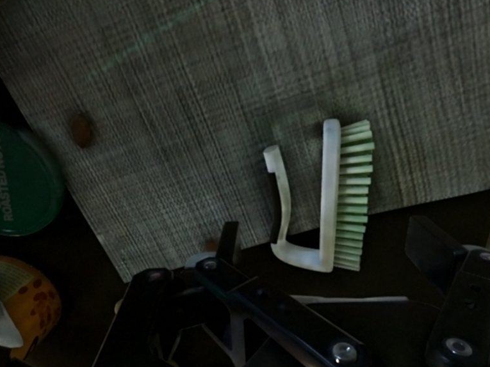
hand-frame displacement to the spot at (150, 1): 95 mm left, 118 mm up and 55 mm forward
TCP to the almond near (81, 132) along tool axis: 49 mm
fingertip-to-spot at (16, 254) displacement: 227 mm left, 55 mm down and 61 mm forward
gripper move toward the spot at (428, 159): 81 mm right, 25 mm up and 48 mm forward
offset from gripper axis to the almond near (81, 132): 148 mm left and 43 mm up
